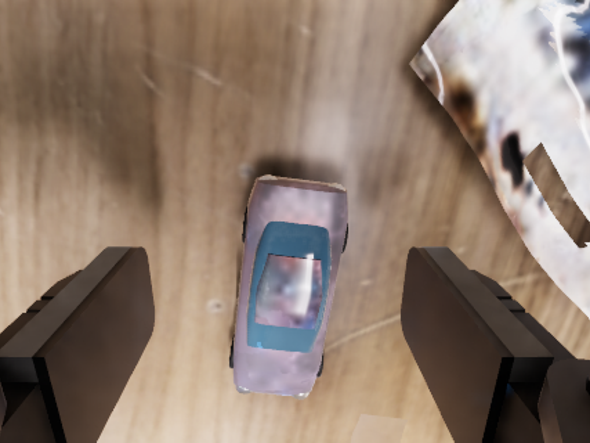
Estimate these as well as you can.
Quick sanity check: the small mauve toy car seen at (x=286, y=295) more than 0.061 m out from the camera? yep
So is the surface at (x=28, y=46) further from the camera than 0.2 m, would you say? nope
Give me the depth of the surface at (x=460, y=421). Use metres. Maybe 0.062 m.
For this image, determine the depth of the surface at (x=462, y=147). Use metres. It's about 0.114 m away.
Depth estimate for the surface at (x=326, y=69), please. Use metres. The depth is 0.106 m.
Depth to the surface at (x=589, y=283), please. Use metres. 0.117 m, roughly.
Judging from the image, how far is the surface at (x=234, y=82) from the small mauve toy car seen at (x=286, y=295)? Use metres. roughly 0.059 m
